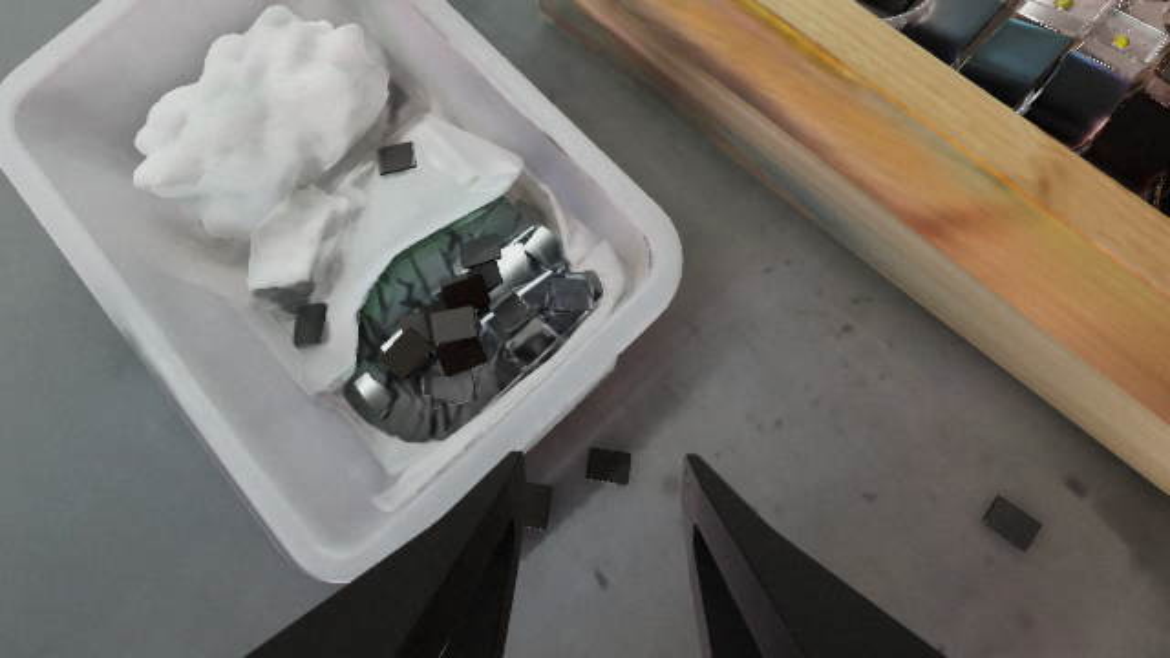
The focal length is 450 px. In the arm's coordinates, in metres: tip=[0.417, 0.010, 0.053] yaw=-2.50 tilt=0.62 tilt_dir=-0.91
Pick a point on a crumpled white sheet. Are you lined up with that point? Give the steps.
Crumpled white sheet: at (265, 178)
Going straight down, the gripper lands at: (606, 439)
Offset right in the picture ≈ -0.153 m
Offset up in the picture ≈ 0.113 m
Picture right, in the arm's axes = (cos(yaw), sin(yaw)) = (cos(-2.50), sin(-2.50)) = (-0.801, -0.598)
Picture up, in the arm's axes = (-sin(yaw), cos(yaw)) = (0.598, -0.801)
Move = offset right × picture right + offset up × picture up = -0.153 × (-0.801, -0.598) + 0.113 × (0.598, -0.801) = (0.190, 0.001) m
Target = tip + move = (0.417, 0.010) + (0.190, 0.001) = (0.607, 0.011) m
Distance to move = √(0.190² + 0.001²) = 0.190 m
Lined up (within 0.02 m)? 0.190 ≥ 0.02, so no
